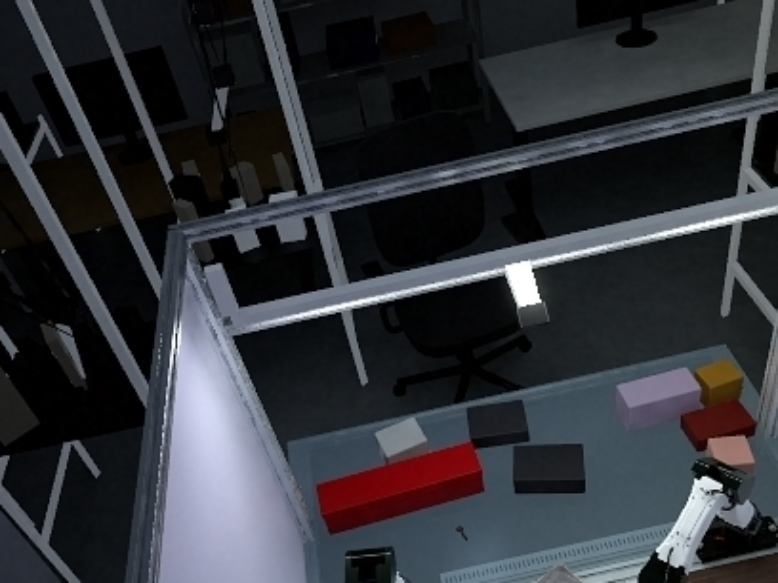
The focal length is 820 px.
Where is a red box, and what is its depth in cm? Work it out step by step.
Position in the image: (340, 503)
Endpoints: (320, 510), (480, 465)
Apparent size = √((480 − 320)² + (510 − 465)²) = 166 px
Real size ≈ 42.1 cm
Depth = focal length × real size / apparent size = 820 × 42.1 / 166 = 208.0 cm
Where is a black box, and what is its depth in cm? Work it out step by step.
Position in the image: (527, 473)
Endpoints: (513, 468), (585, 468)
Apparent size = 585 − 513 = 72 px
Real size ≈ 18.1 cm
Depth = focal length × real size / apparent size = 820 × 18.1 / 72 = 206.1 cm
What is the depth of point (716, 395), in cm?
217.2
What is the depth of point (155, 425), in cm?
114.4
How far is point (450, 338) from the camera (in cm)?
302.0
